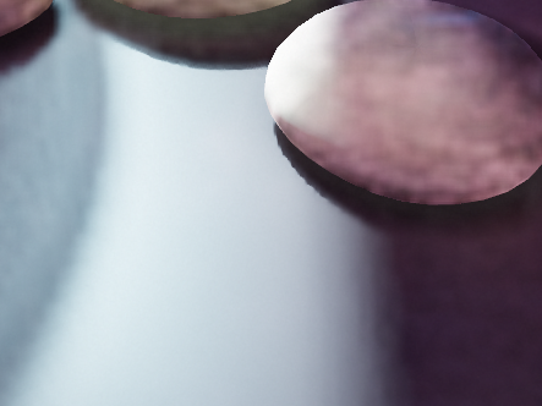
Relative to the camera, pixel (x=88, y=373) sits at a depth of 22.6 cm.
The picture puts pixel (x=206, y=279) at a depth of 24.4 cm.
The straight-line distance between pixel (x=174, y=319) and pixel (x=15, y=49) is 10.0 cm.
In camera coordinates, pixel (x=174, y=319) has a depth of 23.6 cm.
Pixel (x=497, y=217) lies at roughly 25.8 cm from the camera.
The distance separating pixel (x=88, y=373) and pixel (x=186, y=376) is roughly 1.7 cm.
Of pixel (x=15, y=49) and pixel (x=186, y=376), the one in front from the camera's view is pixel (x=186, y=376).
